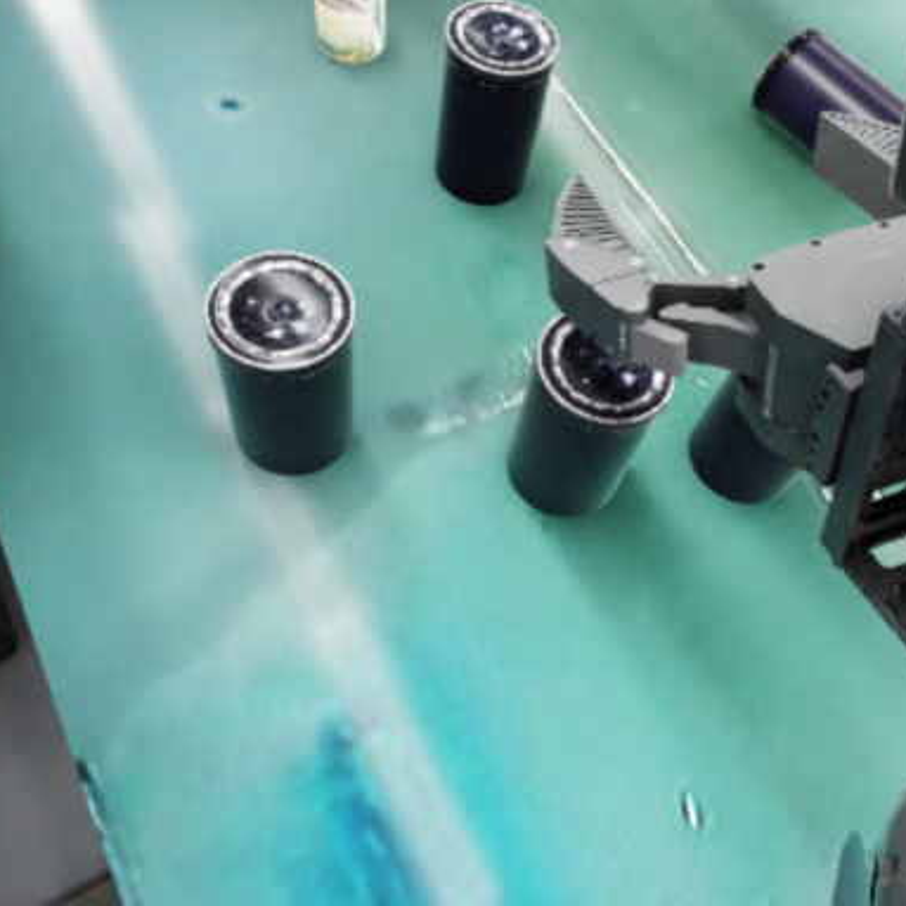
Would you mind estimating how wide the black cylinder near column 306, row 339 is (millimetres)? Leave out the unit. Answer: 58
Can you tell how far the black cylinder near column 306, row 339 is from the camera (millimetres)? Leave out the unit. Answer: 370
